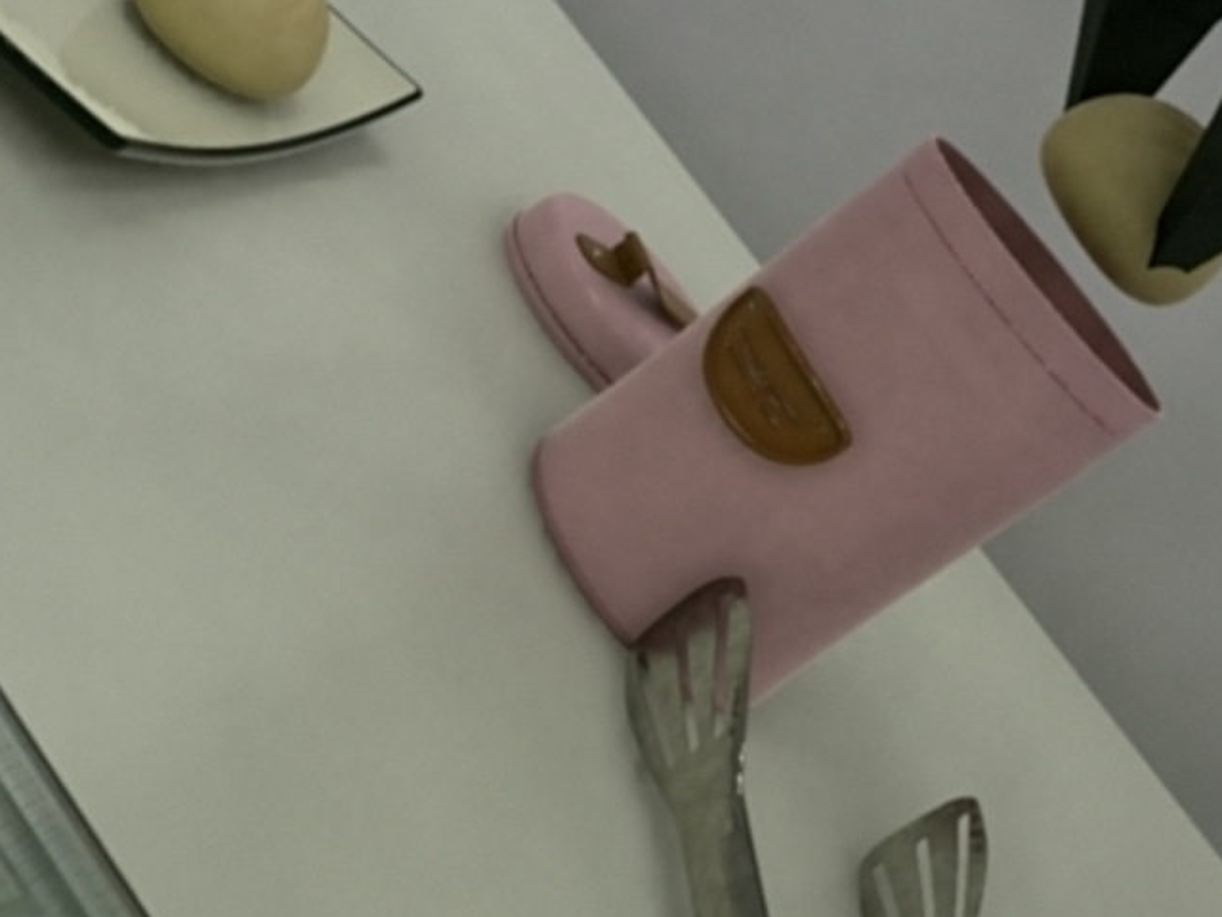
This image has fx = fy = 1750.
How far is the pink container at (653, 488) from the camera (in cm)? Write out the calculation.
Real span ≈ 10.0 cm
Edge pixels: (721, 299), (934, 576)
Apparent span = √((934 - 721)² + (576 - 299)²) = 349 px
Distance from the camera = focal length × real span / apparent span = 1750 × 10.0 / 349 = 50.1 cm
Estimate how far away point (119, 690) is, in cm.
32.9
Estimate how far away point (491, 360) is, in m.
0.57
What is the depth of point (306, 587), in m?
0.40
